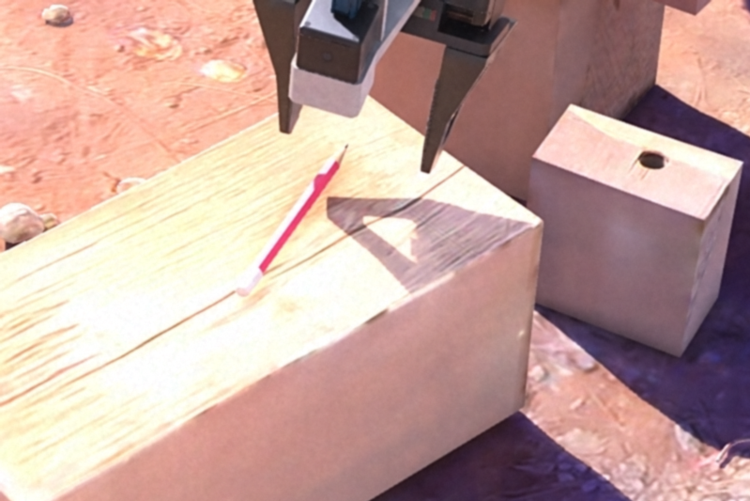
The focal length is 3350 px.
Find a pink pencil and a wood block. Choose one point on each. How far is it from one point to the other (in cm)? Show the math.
Pink pencil: at (331, 164), depth ≈ 161.3 cm
Wood block: at (655, 283), depth ≈ 170.9 cm
Offset in the image plane ≈ 16.6 cm
Depth offset = 170.9 − 161.3 = 9.6 cm
Total distance = √(offset in the image plane² + depth offset²) = √(16.6² + 9.6²) = 19.2 cm
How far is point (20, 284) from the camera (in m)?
1.539
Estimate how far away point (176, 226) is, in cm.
158.2
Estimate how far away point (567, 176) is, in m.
1.686
